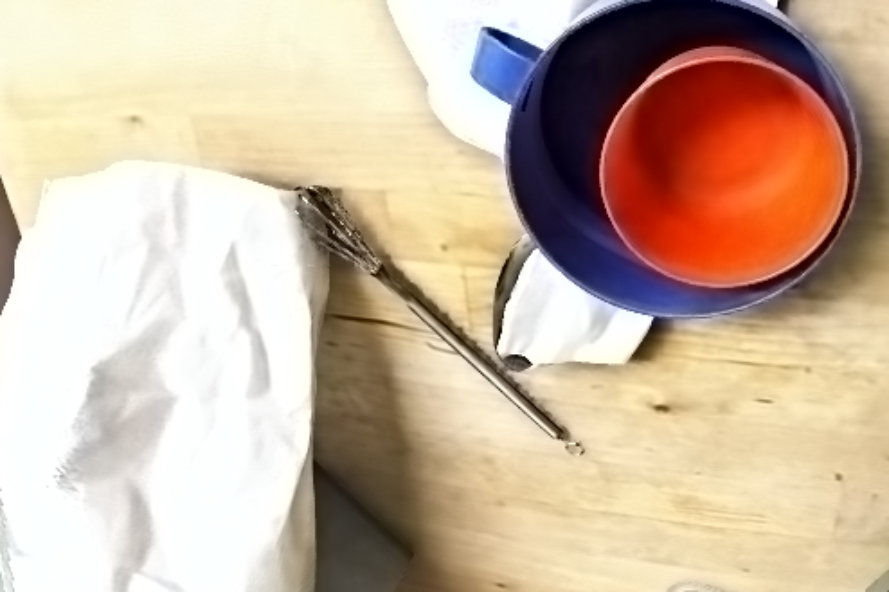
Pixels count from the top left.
The red container at [704, 200]: how wide?
7 centimeters

